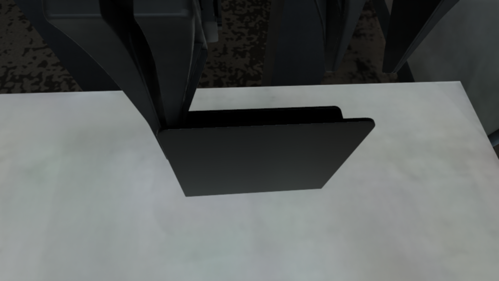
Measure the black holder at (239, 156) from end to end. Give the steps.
Physical size ≈ 12.4 cm
Edges: (165, 155), (360, 143)
Apparent size = √((360 - 165)² + (155 - 143)²) = 195 px
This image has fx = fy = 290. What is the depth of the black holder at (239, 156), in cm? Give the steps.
Depth = focal length × physical size / apparent size = 290 × 12.4 / 195 = 18.4 cm
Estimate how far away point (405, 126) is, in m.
0.382
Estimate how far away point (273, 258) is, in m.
0.302
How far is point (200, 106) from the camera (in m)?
0.383
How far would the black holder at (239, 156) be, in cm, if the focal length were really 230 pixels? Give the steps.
Depth = focal length × physical size / apparent size = 230 × 12.4 / 195 = 14.6 cm
